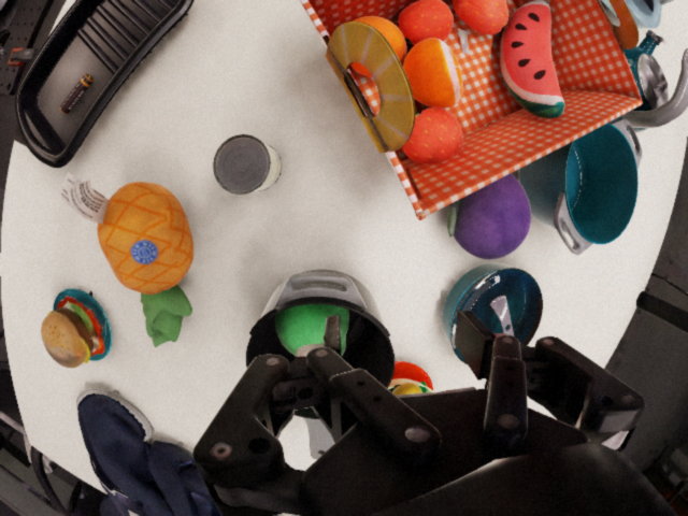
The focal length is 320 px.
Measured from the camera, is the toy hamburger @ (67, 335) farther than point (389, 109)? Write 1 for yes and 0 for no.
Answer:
1
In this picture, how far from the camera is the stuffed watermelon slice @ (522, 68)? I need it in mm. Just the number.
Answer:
215
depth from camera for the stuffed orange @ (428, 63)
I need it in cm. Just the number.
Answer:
19.8
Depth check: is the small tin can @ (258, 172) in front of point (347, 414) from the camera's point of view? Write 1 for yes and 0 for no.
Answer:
0
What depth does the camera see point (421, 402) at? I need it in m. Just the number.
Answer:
0.091
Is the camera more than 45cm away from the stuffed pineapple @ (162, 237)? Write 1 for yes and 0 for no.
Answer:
0
